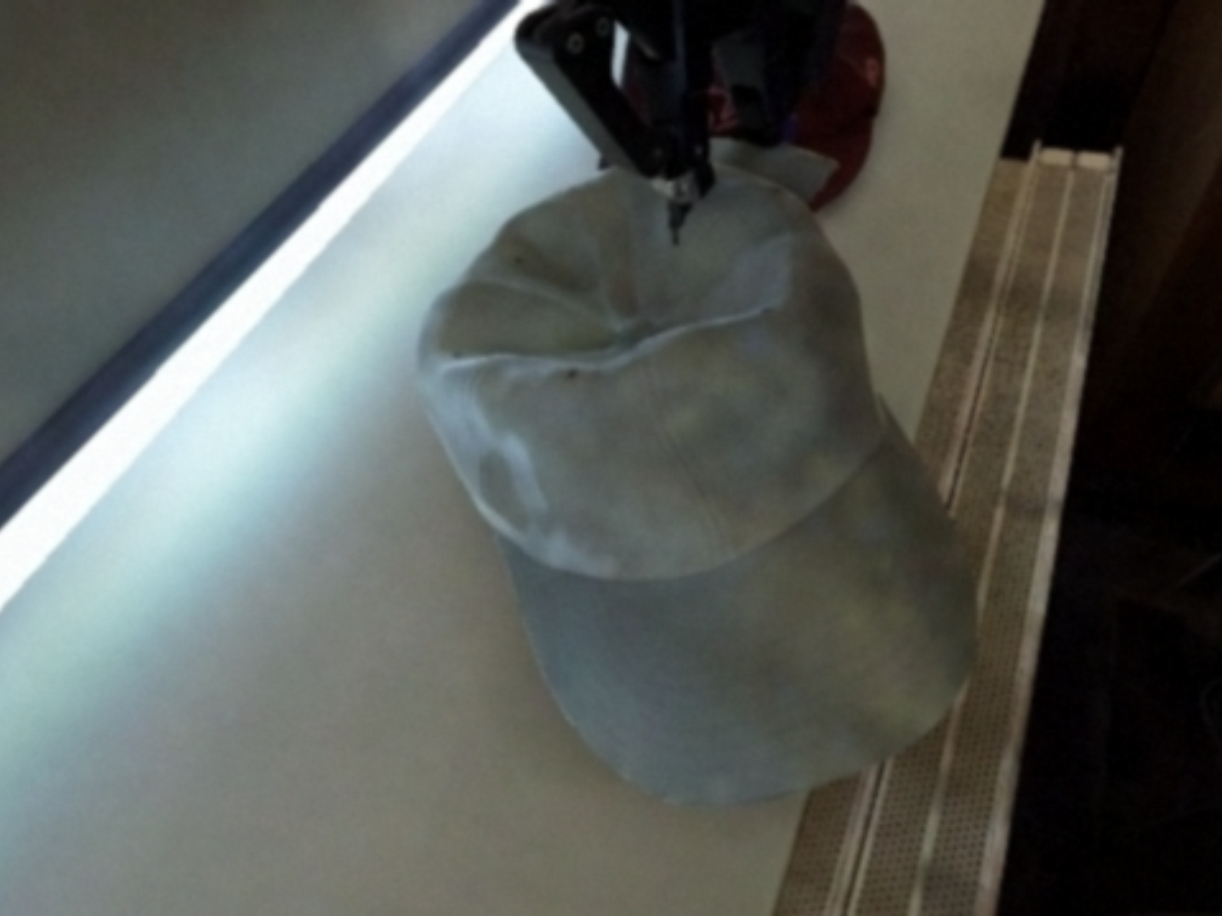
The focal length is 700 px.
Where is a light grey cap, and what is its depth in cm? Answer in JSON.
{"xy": [702, 560], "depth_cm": 24.4}
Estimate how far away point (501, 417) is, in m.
0.237
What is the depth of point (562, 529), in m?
0.259
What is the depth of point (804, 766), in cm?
21.2
